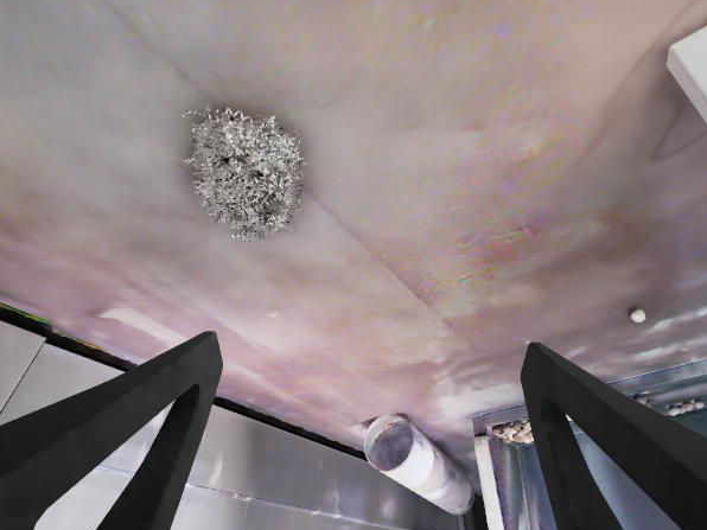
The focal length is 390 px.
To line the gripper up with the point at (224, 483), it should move 146 millimetres left and 284 millimetres down.
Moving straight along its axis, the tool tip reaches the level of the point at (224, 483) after 131 millimetres.
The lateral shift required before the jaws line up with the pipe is 53 millimetres right.
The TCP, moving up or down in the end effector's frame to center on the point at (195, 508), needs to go 286 millimetres down.
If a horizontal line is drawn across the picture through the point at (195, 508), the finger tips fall above it.
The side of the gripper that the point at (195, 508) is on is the left.
